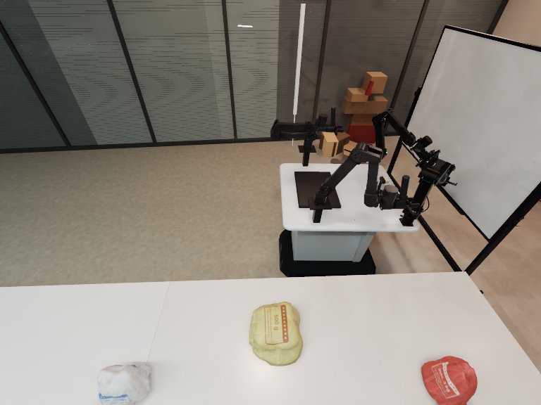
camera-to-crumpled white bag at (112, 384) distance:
735 millimetres
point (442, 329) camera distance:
991 millimetres
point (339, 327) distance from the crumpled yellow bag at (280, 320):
257 millimetres
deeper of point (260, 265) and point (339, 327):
Point (260, 265)
